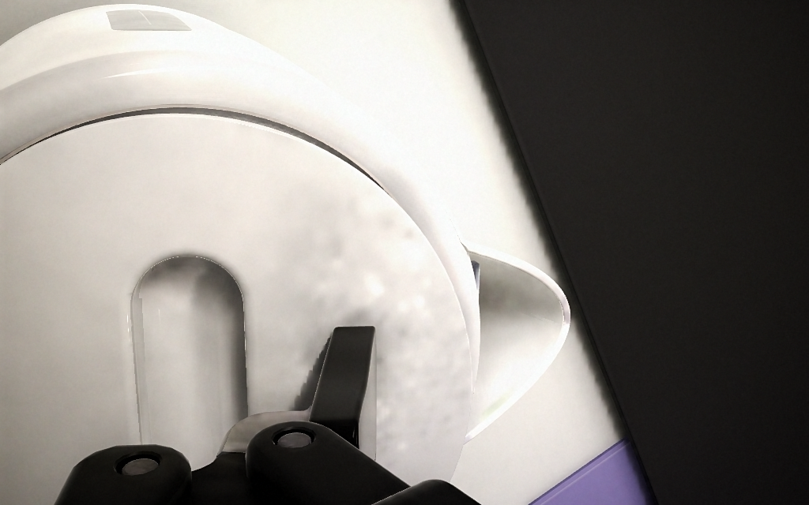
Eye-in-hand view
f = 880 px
Which way is point x=223, y=12 from the gripper, left or right?

Left.

How much farther forward along the gripper's pointing direction is point x=223, y=12 than the fingertips? In metres, please.

Roughly 0.15m.

How far ahead of the fingertips, in the direction they point, is point x=564, y=263? In metres, please.

Roughly 0.19m.

I need to know whether point x=532, y=72 is less than 0.1m from the hand's fingertips.

Nope.

Work out whether, in its camera frame, the gripper shifts up or down to point straight at point x=223, y=12.

Up.

